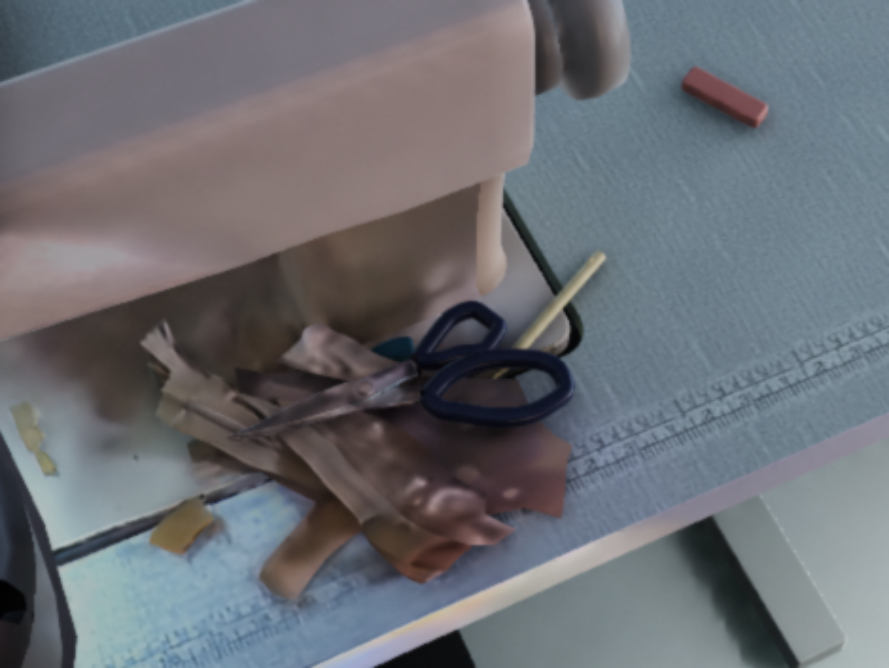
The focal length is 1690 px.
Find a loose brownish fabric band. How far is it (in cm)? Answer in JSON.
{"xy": [435, 504], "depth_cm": 92.3}
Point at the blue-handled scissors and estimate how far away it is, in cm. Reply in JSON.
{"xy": [488, 356], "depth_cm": 95.8}
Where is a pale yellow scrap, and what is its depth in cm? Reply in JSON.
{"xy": [34, 436], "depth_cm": 94.4}
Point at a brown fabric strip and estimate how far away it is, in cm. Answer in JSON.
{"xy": [316, 532], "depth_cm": 92.6}
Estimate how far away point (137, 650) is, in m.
0.895
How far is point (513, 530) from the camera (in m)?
0.933
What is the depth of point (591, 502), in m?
0.954
